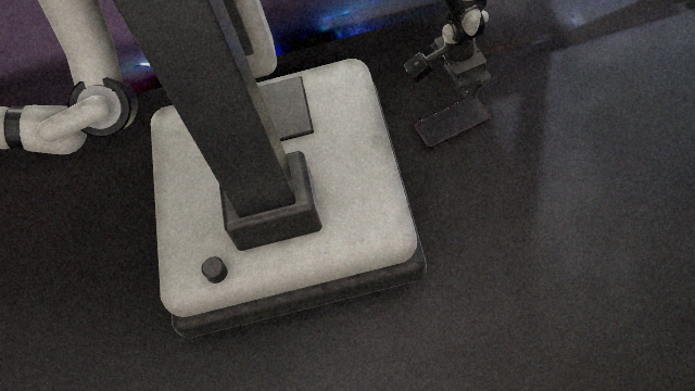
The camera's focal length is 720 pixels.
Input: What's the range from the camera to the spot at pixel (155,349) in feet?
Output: 4.7
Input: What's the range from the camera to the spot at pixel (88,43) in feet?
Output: 3.3
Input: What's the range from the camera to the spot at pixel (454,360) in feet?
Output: 4.3
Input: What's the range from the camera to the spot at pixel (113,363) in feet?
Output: 4.7
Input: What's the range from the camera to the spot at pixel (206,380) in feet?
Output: 4.5
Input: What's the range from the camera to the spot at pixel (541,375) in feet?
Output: 4.2
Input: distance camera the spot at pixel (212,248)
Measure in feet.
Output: 4.3
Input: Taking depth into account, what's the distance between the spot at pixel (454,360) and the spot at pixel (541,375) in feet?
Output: 0.5
